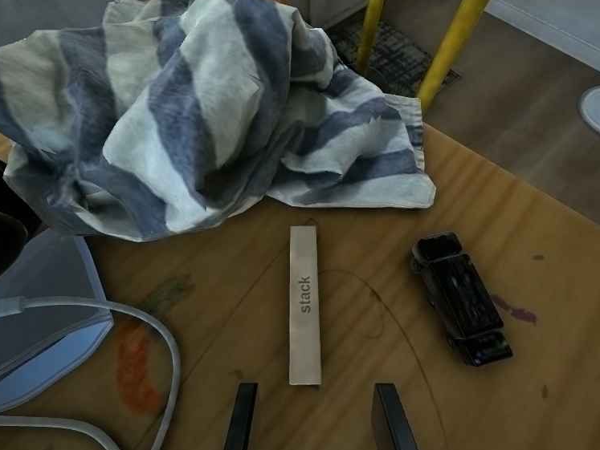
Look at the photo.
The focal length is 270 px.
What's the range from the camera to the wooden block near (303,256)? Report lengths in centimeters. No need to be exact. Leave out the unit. 14
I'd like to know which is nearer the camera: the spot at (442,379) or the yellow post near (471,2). spot at (442,379)
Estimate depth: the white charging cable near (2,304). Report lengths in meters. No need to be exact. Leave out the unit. 0.12
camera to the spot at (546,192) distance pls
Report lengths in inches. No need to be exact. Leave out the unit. 50
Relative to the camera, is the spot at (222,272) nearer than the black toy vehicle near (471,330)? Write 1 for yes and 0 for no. 0
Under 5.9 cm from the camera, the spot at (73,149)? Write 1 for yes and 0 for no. 0
